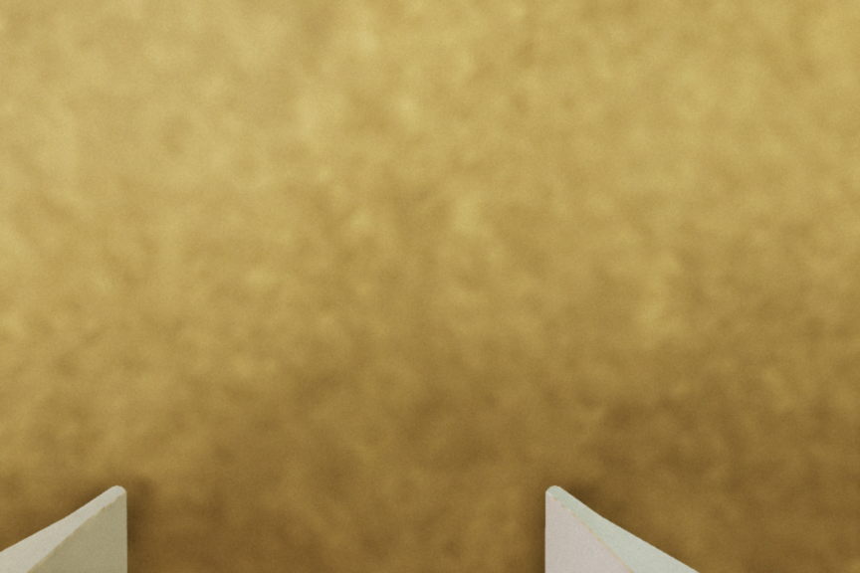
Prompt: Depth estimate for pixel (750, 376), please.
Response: 0.137 m

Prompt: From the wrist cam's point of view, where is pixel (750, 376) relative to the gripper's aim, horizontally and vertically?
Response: 0.070 m right / 0.025 m up

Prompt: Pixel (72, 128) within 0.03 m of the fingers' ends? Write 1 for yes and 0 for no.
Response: 0

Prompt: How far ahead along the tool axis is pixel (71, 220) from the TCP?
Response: 0.010 m

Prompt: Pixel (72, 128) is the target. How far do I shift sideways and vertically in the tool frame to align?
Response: 0.044 m left / 0.066 m up

